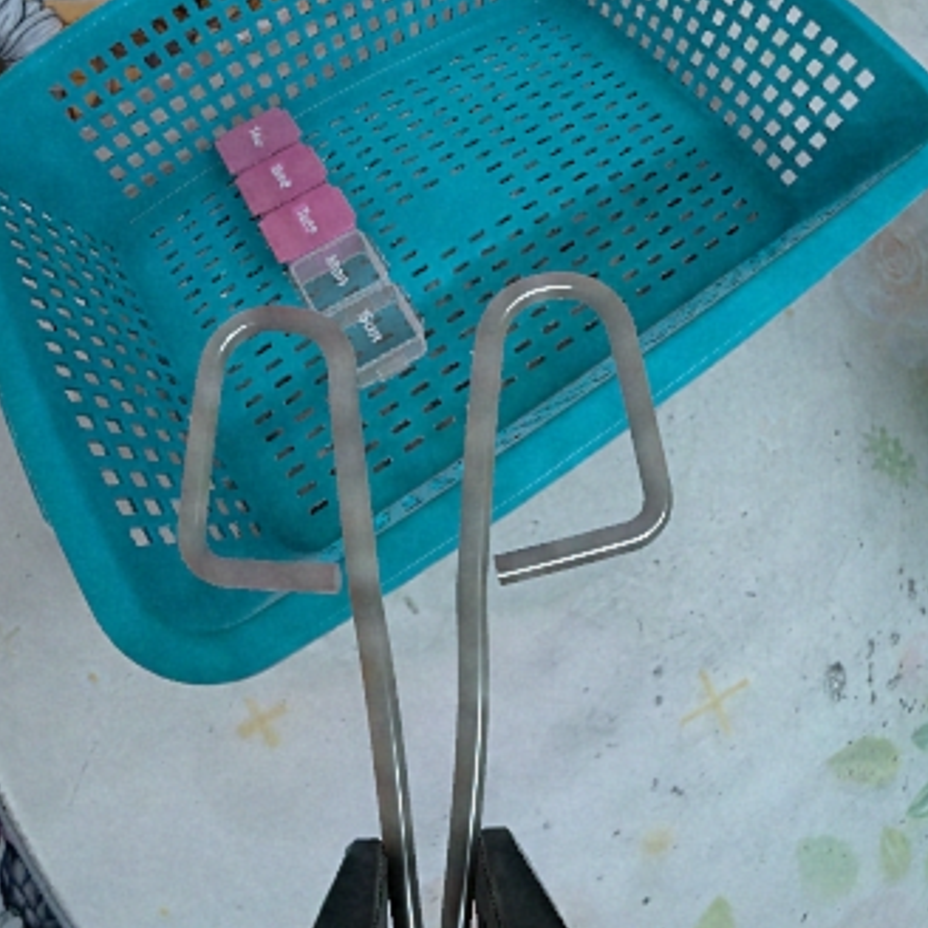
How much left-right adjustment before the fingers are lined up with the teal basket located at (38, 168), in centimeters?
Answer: To line the gripper up with the teal basket located at (38, 168), it needs to move 16.7 centimeters to the left.
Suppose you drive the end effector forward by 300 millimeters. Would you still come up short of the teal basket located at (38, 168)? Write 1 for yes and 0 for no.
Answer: 0
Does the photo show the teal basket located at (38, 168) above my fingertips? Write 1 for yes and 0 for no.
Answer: 1.
